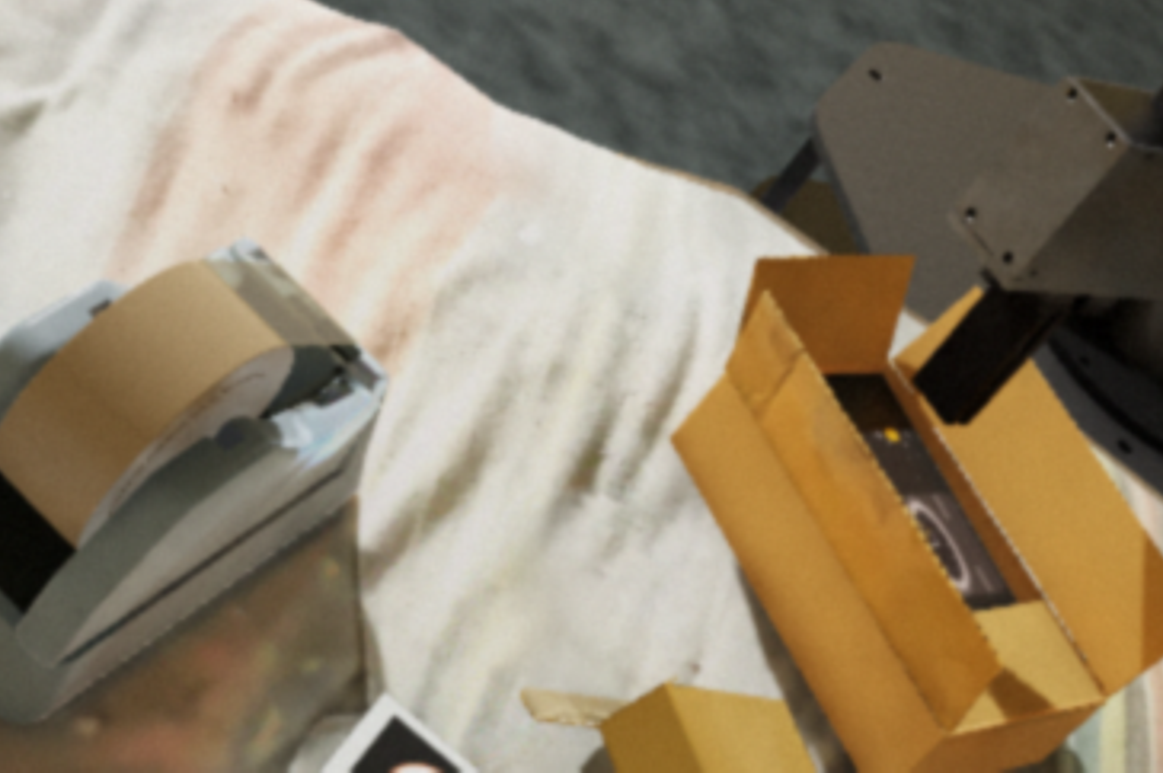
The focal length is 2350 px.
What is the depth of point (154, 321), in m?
0.816
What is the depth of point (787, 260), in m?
1.112
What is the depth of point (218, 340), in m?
0.823
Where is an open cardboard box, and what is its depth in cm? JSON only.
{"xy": [883, 685], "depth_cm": 103.3}
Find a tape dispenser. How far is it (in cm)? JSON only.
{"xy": [158, 372], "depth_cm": 80.7}
